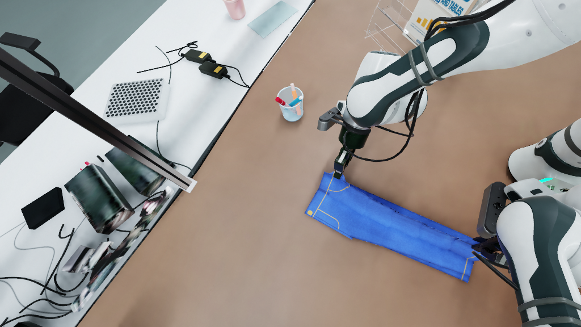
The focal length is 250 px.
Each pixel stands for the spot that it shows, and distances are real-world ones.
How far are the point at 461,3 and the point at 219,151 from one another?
90.4 cm

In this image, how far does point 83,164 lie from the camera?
3.303 feet

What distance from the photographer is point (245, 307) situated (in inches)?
28.94

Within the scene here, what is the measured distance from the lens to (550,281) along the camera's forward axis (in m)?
0.298

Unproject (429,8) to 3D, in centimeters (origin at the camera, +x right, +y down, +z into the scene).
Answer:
(45.6, -51.0, 83.8)

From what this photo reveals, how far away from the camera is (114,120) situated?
102.9 centimetres

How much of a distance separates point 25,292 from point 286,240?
87.3 cm

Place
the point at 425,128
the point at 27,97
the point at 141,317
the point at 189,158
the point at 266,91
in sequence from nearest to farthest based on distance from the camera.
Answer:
the point at 141,317, the point at 425,128, the point at 189,158, the point at 266,91, the point at 27,97

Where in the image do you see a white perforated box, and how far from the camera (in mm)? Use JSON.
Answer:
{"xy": [144, 93], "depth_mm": 1046}

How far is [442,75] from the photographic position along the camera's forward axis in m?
0.391

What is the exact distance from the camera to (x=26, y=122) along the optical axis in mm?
1463

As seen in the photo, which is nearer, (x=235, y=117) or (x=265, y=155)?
(x=265, y=155)

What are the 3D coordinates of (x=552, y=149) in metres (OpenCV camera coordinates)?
(0.670, -0.037, 0.650)

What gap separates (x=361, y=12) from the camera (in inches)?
45.44

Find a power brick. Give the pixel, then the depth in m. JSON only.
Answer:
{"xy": [210, 68], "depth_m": 1.088}

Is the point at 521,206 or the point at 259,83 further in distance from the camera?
the point at 259,83

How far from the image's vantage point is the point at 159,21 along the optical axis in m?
1.304

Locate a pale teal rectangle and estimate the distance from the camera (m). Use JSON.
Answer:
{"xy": [257, 24], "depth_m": 1.203}

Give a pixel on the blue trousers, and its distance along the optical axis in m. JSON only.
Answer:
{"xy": [421, 244], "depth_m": 0.735}

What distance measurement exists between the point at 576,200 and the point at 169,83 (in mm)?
1284

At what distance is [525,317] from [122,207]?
39.81 inches
